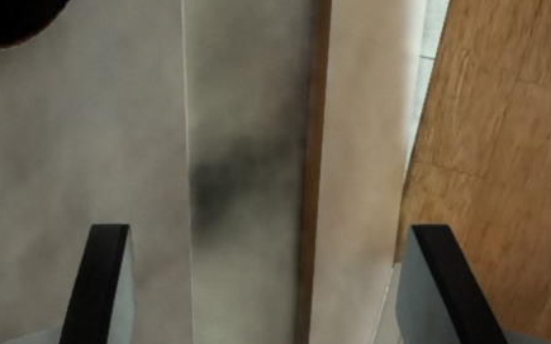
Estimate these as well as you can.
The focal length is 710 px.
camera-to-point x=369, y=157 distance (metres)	0.705
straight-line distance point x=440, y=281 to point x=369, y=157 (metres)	0.595
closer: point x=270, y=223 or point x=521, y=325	point x=270, y=223
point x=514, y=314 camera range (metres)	1.243
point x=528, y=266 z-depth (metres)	1.192
